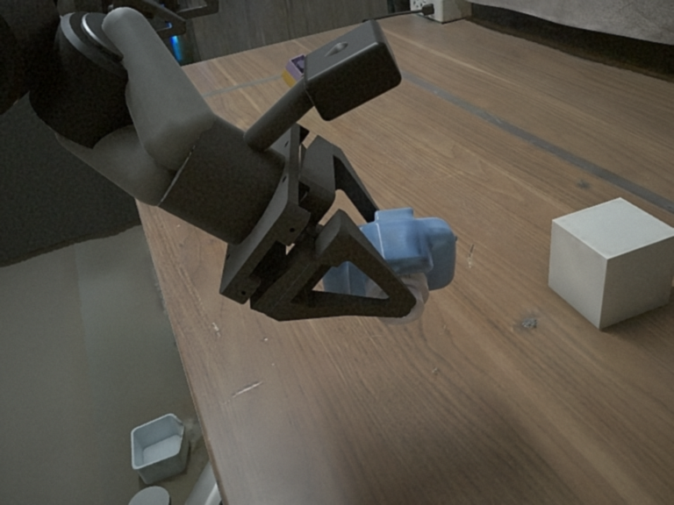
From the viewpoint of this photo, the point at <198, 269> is 62.6 centimeters away.
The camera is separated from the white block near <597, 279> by 46.1 centimeters.
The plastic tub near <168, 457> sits 145.6 centimeters from the camera.
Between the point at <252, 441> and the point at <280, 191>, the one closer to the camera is the point at <280, 191>.
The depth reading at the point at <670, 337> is 46.2 centimeters.
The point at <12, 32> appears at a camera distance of 26.7 centimeters.
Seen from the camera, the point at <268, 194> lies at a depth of 31.5 centimeters.
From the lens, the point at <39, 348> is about 198.1 centimeters away.
